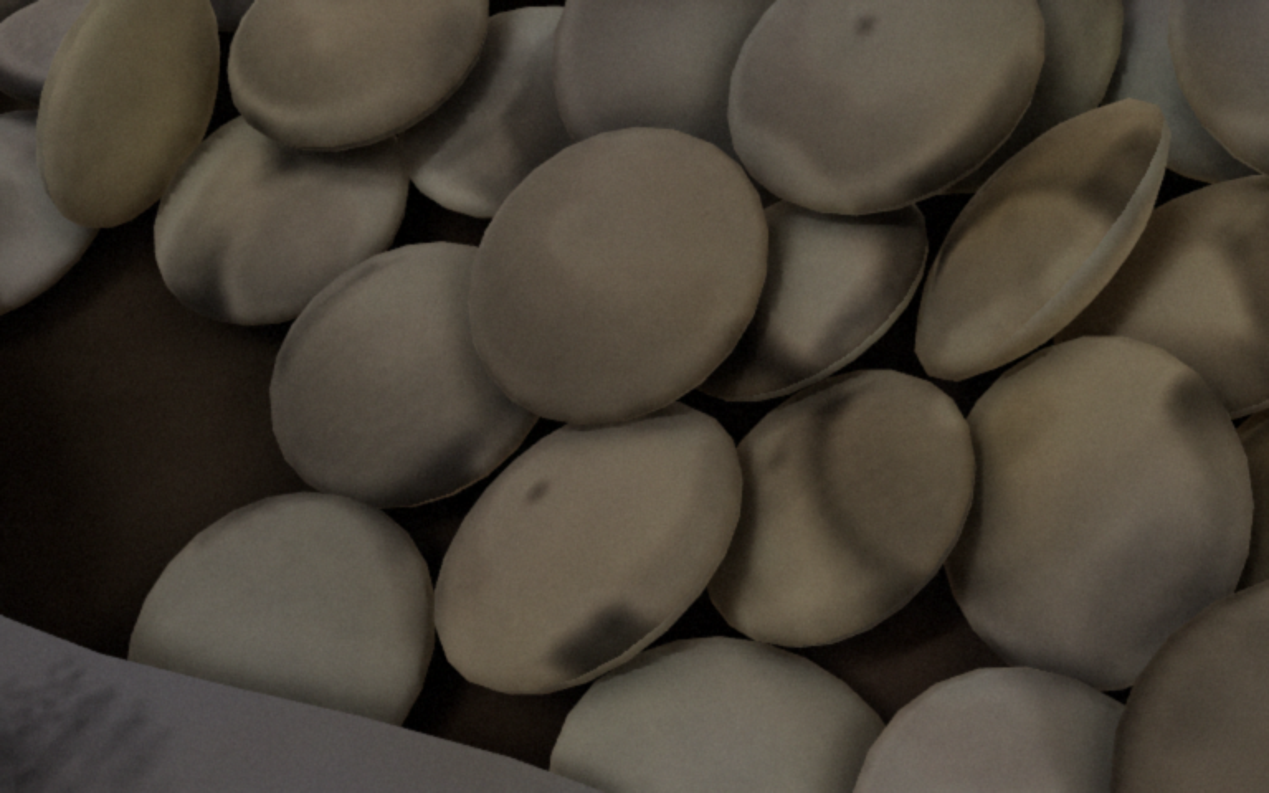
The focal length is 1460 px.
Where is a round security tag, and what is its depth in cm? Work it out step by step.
Location: (640, 288)
Edge pixels: (502, 391), (733, 160)
Size in the image = √((733 - 502)² + (391 - 160)²) = 327 px
Actual size ≈ 4.4 cm
Depth = focal length × actual size / size in the image = 1460 × 4.4 / 327 = 19.6 cm
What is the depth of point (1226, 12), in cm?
18.5
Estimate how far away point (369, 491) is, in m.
0.207
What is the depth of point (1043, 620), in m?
0.172
